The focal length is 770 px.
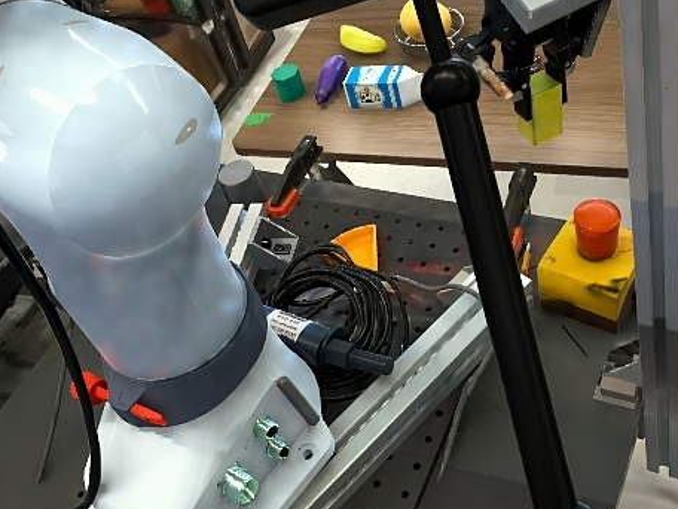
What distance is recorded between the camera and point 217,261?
0.50m

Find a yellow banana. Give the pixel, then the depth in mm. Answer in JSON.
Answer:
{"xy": [372, 46], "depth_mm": 1104}

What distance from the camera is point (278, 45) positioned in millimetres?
2539

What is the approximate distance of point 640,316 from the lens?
1.849ft

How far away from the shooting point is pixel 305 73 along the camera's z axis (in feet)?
3.71

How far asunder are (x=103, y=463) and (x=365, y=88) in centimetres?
62.2

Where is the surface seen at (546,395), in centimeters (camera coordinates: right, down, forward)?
(9.2, 6.3, 34.9)

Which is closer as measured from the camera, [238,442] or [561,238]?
[238,442]

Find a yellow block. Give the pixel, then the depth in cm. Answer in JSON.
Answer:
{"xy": [549, 119], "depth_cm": 71.0}

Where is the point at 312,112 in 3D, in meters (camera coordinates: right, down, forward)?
(-0.036, -0.197, 1.063)

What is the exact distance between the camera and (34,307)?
1786 millimetres

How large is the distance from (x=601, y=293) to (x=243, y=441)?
32.6 centimetres

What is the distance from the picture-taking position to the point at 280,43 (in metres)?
2.54

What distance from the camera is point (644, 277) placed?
53.0 cm

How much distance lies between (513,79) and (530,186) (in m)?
0.16

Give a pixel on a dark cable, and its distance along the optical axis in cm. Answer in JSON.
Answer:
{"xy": [307, 252], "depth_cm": 75.9}

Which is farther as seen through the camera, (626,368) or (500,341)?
(626,368)

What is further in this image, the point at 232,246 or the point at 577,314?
the point at 232,246

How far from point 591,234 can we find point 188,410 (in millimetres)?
358

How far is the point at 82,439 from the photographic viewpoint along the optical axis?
75.4 centimetres

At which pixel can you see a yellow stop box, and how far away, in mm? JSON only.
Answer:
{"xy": [607, 293], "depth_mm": 656}
